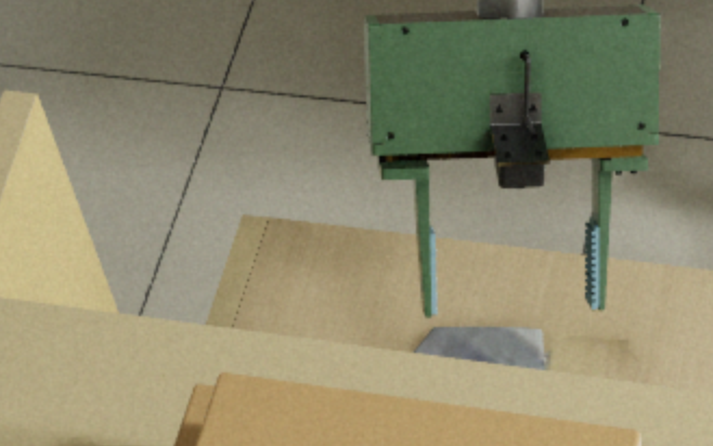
pixel x=198, y=53 observed depth (meters) = 2.7
pixel x=705, y=154 distance from pixel x=198, y=53 (meters) = 0.6
depth of pixel x=61, y=135 (meters) = 2.7
measured depth of pixel x=445, y=189 (meters) = 2.6
pixel x=649, y=228 observed depth (meters) = 2.5
pixel x=61, y=135 distance from pixel x=146, y=263 (meters) = 0.2
